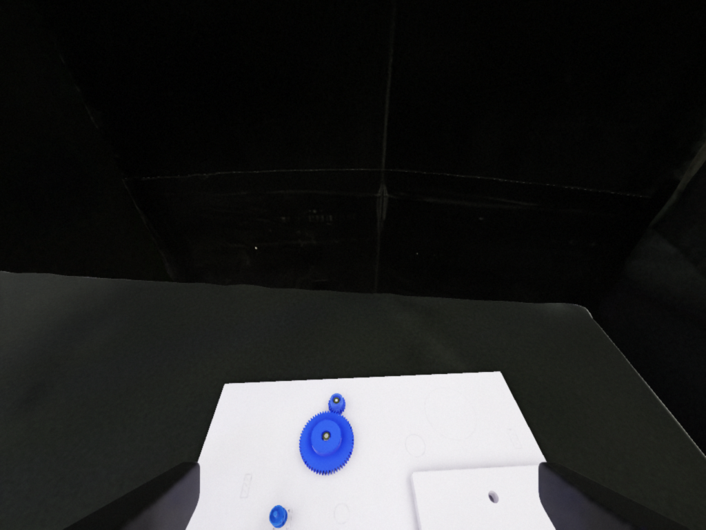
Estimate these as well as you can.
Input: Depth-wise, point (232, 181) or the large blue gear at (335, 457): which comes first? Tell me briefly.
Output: That would be the large blue gear at (335, 457).
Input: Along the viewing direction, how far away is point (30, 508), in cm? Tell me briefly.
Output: It's 26.9 cm away.
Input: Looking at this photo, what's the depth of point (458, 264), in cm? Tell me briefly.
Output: Around 100.3 cm.
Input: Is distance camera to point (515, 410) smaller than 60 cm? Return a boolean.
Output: true
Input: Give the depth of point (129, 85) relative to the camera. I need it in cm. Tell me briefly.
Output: Its depth is about 66.5 cm.
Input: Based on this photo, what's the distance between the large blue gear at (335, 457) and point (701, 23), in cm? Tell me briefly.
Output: It comes to 108.1 cm.
